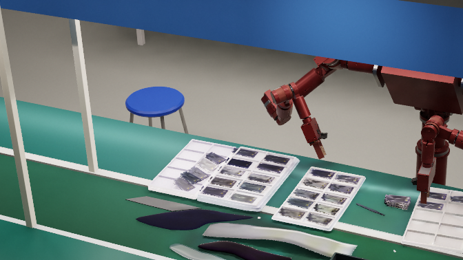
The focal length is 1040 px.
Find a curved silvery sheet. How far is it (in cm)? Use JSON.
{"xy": [308, 241], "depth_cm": 382.7}
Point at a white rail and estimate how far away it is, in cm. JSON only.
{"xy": [58, 162], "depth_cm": 447.2}
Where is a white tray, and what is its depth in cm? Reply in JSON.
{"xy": [433, 230], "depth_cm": 385.8}
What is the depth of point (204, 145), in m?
4.495
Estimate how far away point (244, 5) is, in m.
3.388
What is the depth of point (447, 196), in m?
4.055
